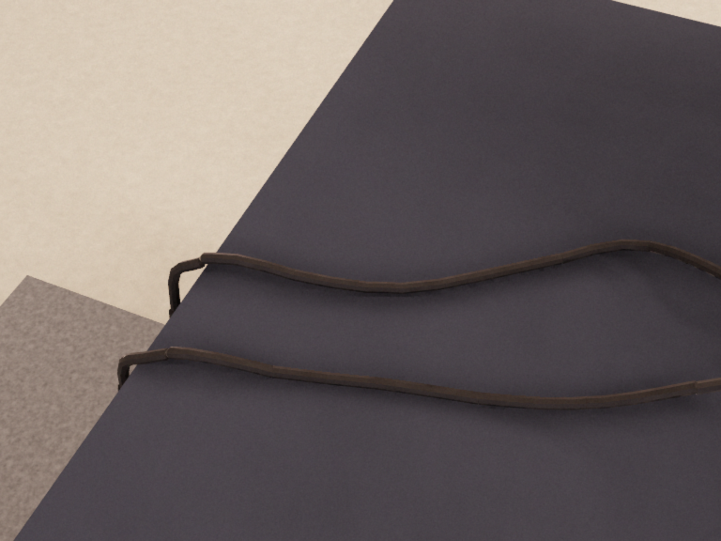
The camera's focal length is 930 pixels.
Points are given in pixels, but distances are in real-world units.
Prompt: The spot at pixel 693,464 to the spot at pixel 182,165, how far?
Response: 93.2 cm

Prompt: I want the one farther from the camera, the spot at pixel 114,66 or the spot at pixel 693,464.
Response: The spot at pixel 114,66

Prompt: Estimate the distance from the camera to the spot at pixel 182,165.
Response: 116.1 cm

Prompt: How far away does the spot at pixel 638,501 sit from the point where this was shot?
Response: 30.4 cm

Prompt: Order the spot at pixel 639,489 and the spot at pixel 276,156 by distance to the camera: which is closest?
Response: The spot at pixel 639,489

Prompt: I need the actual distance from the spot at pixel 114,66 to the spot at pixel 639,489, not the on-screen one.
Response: 112.6 cm

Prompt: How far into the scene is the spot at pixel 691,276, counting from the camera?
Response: 36.6 cm

